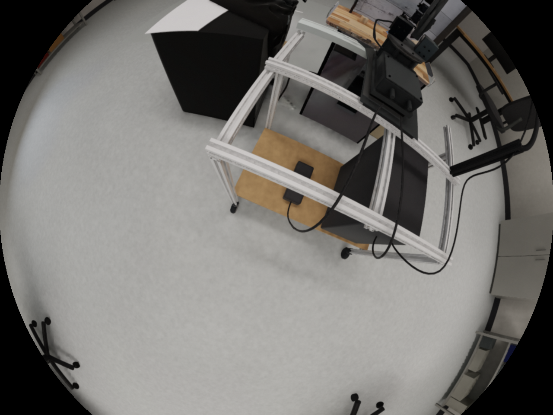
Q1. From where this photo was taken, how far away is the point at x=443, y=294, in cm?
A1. Close to 89.8 cm.

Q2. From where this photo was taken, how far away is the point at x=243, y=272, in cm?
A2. Close to 75.1 cm.

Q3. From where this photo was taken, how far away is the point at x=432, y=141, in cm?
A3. Close to 106.2 cm.

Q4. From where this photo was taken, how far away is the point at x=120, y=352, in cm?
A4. Close to 56.9 cm.

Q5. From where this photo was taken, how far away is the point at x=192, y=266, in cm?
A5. Close to 72.2 cm.

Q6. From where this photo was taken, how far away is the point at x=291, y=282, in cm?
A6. Close to 77.3 cm.

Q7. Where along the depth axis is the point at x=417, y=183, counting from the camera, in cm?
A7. That's 38.9 cm.

